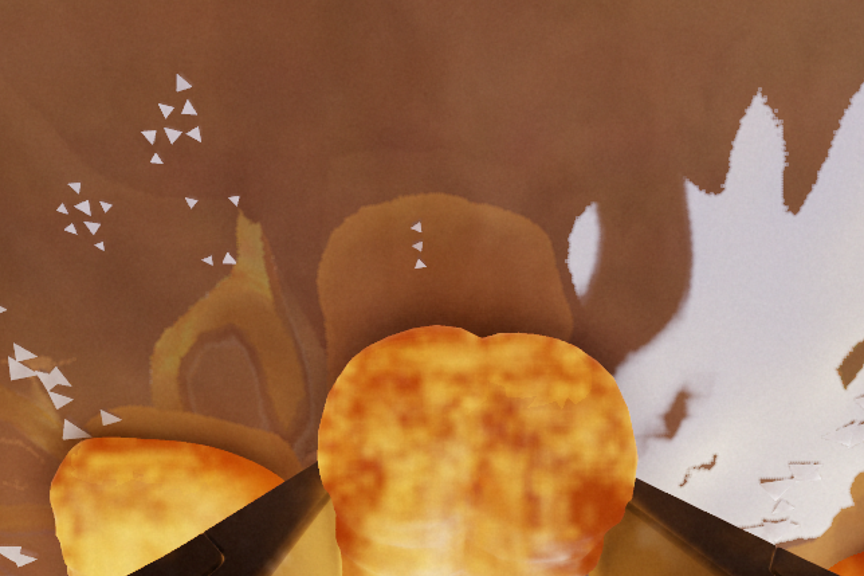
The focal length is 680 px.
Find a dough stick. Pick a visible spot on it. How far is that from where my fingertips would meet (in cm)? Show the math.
Where the fingertips would meet: at (460, 493), depth ≈ 11.0 cm
Dough stick: at (491, 537), depth ≈ 8.7 cm
Forward = object depth − fingertip depth = 8.7 − 11.0 = -2.3 cm
Right of the fingertips ≈ 0.2 cm
Down from the fingertips ≈ 0.2 cm
Straight-line distance = √(forward² + right² + down²) = √((-2.3)² + 0.2² + 0.2²) = 2.3 cm
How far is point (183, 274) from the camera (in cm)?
10.0
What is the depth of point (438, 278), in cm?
10.0
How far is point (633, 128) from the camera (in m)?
0.09
